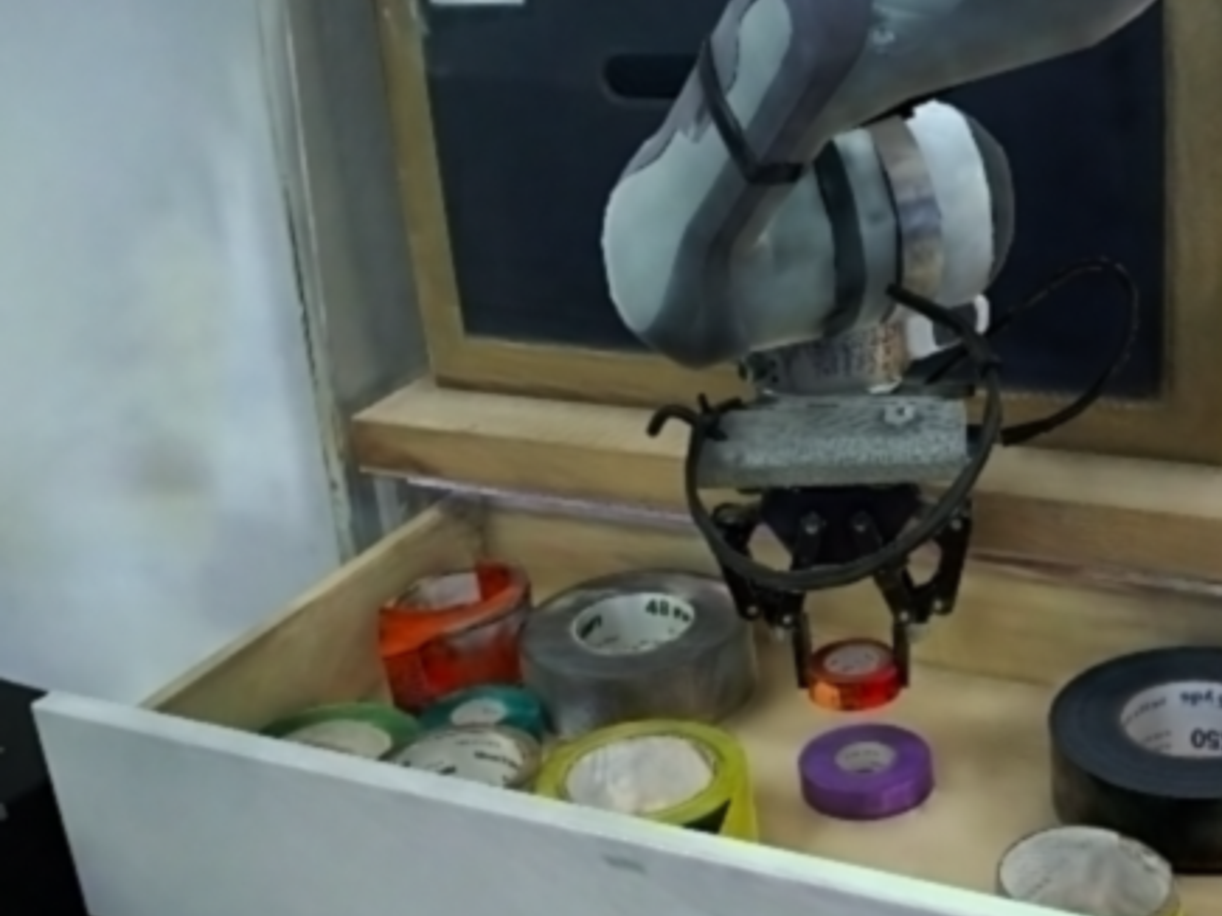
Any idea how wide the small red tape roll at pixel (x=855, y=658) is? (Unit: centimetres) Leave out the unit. 4.6
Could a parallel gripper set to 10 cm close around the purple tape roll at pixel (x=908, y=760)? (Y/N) Y
